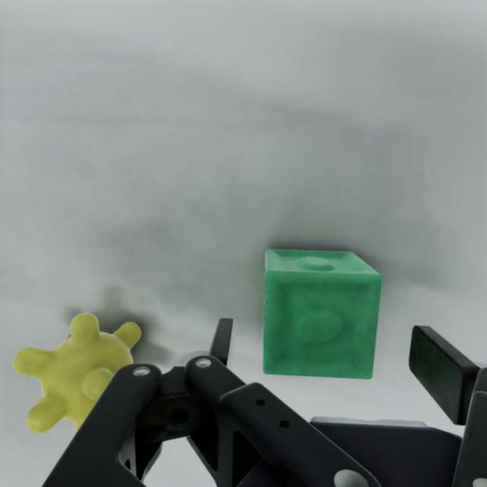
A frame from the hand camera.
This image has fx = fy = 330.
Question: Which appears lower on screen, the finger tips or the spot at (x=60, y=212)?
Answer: In the frame, the finger tips appear lower than the spot at (x=60, y=212).

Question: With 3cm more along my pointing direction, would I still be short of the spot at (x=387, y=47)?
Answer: yes

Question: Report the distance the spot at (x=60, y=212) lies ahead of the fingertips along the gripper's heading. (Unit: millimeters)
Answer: 56mm from the fingertips.

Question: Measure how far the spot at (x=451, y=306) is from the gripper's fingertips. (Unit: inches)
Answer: Something like 4.3in.

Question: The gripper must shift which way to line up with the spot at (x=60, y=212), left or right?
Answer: For the spot at (x=60, y=212), it's left.

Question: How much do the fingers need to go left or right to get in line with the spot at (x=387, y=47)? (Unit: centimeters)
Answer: It's 4.3cm right.

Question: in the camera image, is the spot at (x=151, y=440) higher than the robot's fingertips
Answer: No.

